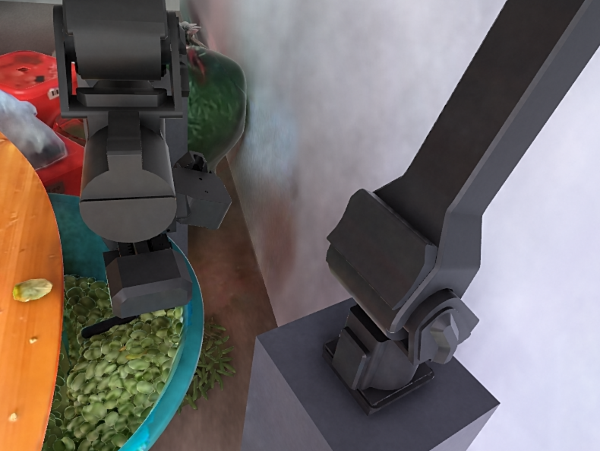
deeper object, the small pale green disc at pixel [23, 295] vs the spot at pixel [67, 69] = The small pale green disc at pixel [23, 295].
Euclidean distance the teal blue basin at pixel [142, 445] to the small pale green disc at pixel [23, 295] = 15.4 centimeters.
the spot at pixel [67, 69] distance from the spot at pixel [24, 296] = 19.2 centimeters.
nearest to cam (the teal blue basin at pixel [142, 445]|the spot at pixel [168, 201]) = The spot at pixel [168, 201].
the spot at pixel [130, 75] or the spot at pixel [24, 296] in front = The spot at pixel [130, 75].
